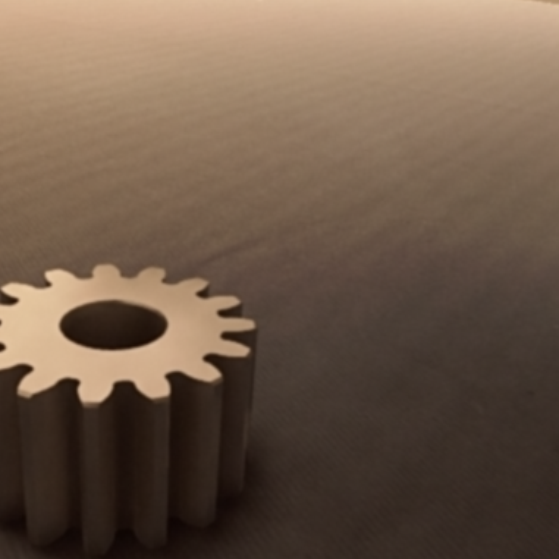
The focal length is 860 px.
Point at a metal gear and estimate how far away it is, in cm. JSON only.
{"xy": [141, 427], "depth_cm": 11.5}
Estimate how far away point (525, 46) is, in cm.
55.8
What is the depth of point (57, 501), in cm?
12.0
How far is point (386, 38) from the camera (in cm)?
52.5
